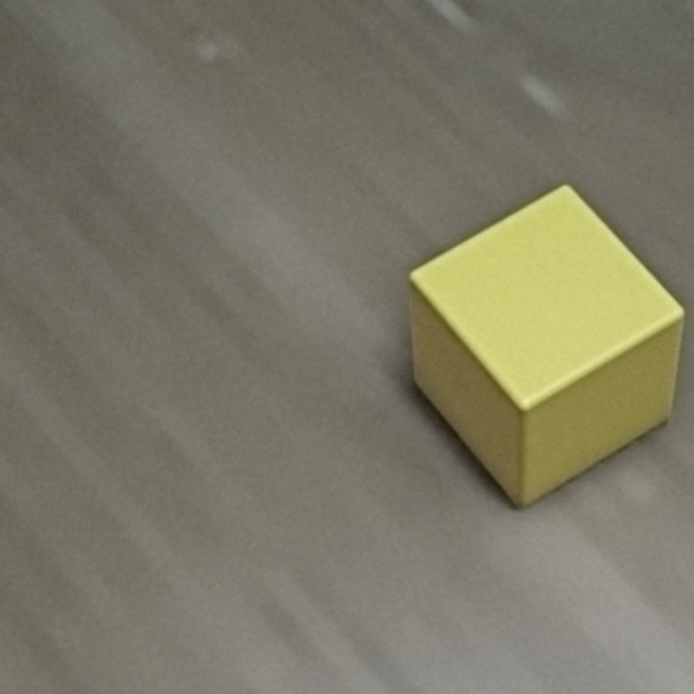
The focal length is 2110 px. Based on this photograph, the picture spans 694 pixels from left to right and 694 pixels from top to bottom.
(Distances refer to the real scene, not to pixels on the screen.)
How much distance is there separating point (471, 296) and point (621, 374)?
0.90 inches

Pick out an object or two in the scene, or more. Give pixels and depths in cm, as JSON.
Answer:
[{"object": "yellow block", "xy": [558, 357], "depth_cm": 27.9}]

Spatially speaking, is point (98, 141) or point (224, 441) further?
point (98, 141)

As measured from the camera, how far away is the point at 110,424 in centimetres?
31.0

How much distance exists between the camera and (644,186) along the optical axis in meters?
0.33

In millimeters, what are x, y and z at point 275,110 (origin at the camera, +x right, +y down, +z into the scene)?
(-12, -38, 342)

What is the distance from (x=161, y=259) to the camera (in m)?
0.33

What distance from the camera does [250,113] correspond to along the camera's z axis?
1.122 feet

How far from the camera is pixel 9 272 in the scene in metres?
0.33

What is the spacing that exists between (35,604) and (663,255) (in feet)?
0.35

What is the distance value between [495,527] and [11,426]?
7.3 cm

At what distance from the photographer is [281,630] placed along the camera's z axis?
0.950ft

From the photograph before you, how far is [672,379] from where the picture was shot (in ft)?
0.97

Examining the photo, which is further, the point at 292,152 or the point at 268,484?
the point at 292,152

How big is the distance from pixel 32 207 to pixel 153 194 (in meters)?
0.02

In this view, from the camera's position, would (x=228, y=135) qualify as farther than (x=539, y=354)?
Yes

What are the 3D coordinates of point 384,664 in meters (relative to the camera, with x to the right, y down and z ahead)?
(0.005, 0.043, 0.286)

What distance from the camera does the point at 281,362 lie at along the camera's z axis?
1.032ft
